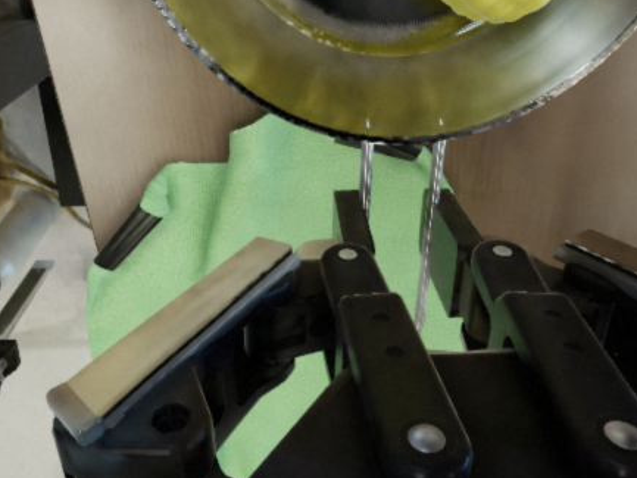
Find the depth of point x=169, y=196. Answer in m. 0.325 meters
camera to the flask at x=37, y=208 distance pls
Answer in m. 0.992 meters
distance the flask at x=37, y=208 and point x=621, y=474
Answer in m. 1.073 meters
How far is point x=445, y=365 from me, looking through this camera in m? 0.098 meters
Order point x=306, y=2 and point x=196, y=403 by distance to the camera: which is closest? point x=196, y=403
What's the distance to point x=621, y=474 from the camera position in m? 0.071 meters
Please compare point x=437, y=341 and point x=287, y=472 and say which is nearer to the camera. point x=287, y=472
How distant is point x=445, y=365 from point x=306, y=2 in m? 0.100 meters
